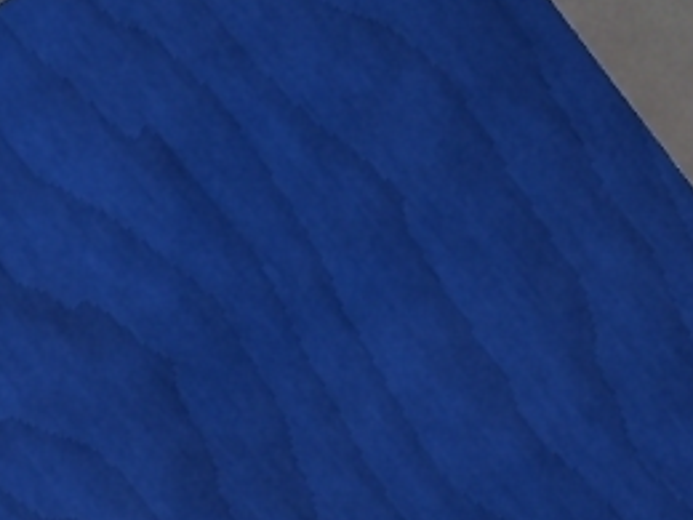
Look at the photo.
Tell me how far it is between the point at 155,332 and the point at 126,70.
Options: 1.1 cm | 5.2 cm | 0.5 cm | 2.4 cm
2.4 cm
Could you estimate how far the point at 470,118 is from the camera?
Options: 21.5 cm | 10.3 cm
21.5 cm
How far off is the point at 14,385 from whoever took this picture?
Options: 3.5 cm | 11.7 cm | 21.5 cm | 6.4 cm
21.5 cm
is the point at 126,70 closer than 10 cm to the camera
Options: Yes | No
No
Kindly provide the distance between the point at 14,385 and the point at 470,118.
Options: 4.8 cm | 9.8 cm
4.8 cm
